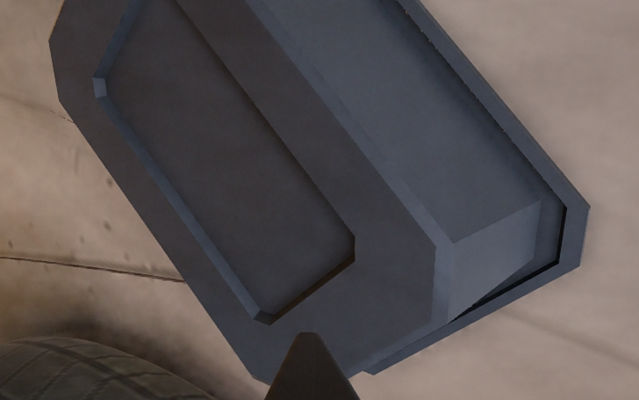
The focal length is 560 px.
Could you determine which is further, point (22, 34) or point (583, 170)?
point (22, 34)

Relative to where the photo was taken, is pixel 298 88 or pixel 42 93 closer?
pixel 298 88

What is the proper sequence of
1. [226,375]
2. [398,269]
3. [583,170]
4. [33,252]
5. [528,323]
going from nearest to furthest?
[398,269], [583,170], [528,323], [226,375], [33,252]

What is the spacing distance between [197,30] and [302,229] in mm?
66

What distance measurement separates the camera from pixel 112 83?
19.3cm

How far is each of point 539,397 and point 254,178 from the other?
127 millimetres

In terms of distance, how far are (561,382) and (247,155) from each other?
0.131 metres

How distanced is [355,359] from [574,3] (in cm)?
11.7

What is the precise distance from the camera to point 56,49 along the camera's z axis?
0.199m

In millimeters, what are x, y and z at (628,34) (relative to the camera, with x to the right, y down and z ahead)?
(82, -44, 149)

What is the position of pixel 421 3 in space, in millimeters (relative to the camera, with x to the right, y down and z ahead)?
(32, -62, 177)

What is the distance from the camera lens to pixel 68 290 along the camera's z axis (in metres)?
0.376

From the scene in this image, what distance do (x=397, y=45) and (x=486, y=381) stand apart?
0.126m

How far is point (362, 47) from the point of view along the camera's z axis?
161 mm

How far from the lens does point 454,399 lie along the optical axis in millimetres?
219

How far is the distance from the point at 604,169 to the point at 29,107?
0.309 meters

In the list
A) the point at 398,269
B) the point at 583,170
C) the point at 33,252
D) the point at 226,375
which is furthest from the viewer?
the point at 33,252

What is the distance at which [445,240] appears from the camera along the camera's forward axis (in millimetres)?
137

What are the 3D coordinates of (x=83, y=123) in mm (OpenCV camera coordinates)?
(-86, -28, 204)

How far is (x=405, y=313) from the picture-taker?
0.148m

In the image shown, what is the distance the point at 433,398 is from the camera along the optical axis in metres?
0.225

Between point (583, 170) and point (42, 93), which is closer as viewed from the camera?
point (583, 170)

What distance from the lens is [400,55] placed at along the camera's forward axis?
171mm
